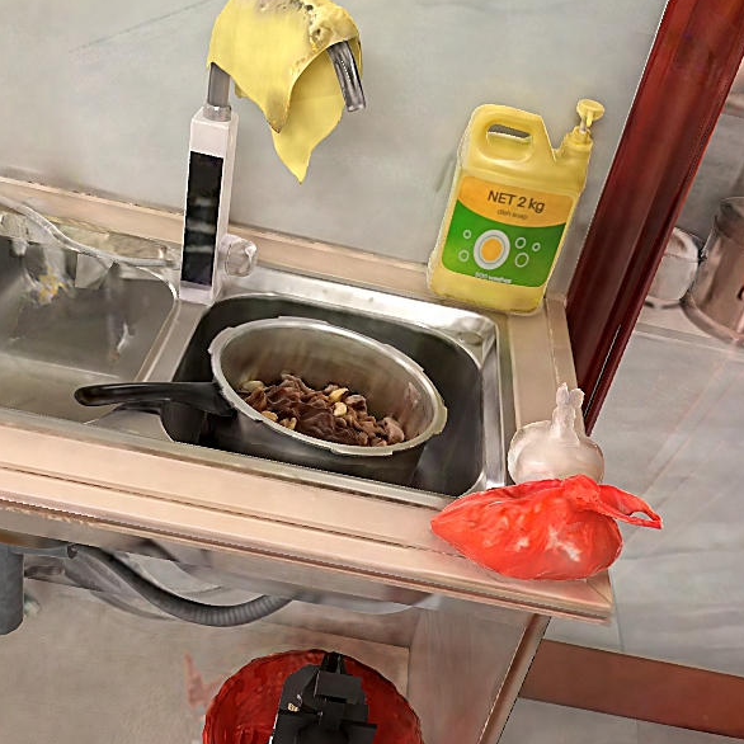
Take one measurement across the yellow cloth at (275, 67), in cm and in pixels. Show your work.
Actual size ≈ 14.9 cm
Edges: (213, 29), (342, 108)
Size in the image = √((342 - 213)² + (108 - 29)²) = 151 px
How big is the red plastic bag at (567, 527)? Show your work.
Actual size ≈ 18.0 cm
Edges: (449, 544), (658, 515)
Size in the image = √((658 - 449)² + (544 - 515)²) = 211 px
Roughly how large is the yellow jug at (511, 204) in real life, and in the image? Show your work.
Actual size ≈ 23.9 cm
Edges: (485, 307), (535, 114)
Size in the image = √((535 - 485)² + (307 - 114)²) = 199 px
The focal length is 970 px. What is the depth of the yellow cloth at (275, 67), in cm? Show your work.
Depth = focal length · actual size / size in the image = 970 · 14.9 / 151 = 95.7 cm
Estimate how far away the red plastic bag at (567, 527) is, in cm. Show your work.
Depth = focal length · actual size / size in the image = 970 · 18.0 / 211 = 82.7 cm
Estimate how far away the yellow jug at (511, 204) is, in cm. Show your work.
Depth = focal length · actual size / size in the image = 970 · 23.9 / 199 = 116.5 cm
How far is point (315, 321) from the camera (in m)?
1.170
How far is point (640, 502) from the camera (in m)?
0.830
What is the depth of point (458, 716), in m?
1.124
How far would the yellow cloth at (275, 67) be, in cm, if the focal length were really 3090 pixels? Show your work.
Depth = focal length · actual size / size in the image = 3090 · 14.9 / 151 = 304.9 cm
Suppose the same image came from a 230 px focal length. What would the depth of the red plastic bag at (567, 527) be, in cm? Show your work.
Depth = focal length · actual size / size in the image = 230 · 18.0 / 211 = 19.6 cm
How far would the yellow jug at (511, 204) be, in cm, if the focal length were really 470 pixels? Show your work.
Depth = focal length · actual size / size in the image = 470 · 23.9 / 199 = 56.4 cm
